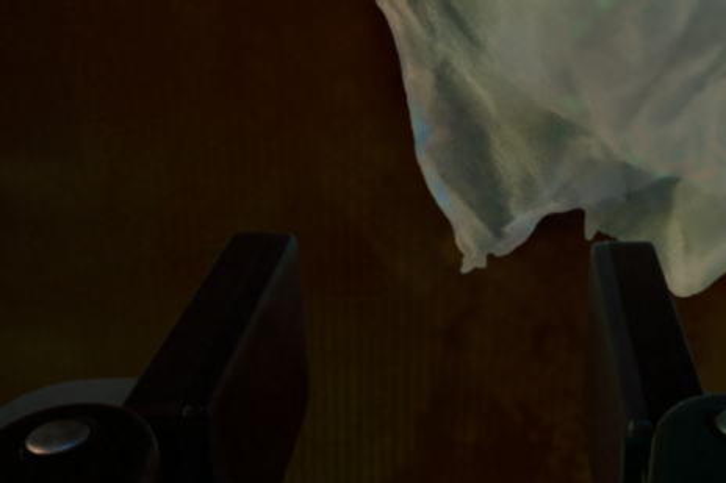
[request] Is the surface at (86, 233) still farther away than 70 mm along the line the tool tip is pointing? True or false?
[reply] true
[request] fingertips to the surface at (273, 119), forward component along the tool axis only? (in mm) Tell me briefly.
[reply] Close to 99 mm.
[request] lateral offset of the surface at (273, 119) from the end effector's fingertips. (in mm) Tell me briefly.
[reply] Roughly 40 mm to the left.
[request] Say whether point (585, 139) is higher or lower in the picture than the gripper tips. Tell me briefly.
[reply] Point (585, 139) is higher in the picture.
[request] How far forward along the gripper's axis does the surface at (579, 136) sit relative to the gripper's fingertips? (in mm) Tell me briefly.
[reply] 101 mm more.
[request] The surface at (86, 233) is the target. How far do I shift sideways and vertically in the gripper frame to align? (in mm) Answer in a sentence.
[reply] It's 80 mm to the left and 26 mm down in the gripper's frame.
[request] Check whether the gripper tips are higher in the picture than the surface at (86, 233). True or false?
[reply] False.
